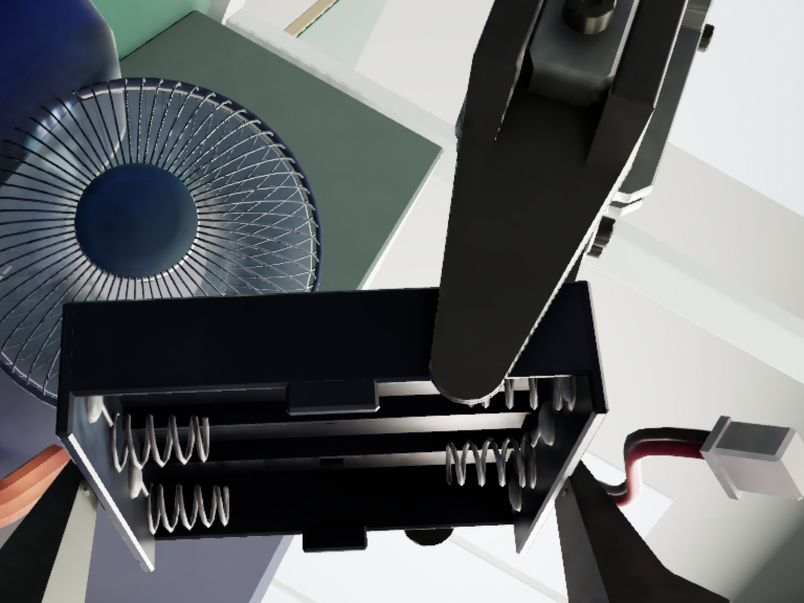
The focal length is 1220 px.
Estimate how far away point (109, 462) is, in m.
0.15
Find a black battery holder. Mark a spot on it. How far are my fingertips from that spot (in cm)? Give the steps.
Where the fingertips would meet: at (331, 450), depth ≈ 15.9 cm
Black battery holder: at (283, 411), depth ≈ 16.0 cm
Ahead = object depth − fingertip depth = 16.0 − 15.9 = 0.1 cm
Right of the fingertips ≈ -0.6 cm
Down from the fingertips ≈ -0.5 cm
Distance = √(ahead² + right² + down²) = √(0.1² + (-0.6)² + (-0.5)²) = 0.8 cm
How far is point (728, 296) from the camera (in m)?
1.12
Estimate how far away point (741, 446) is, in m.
0.11
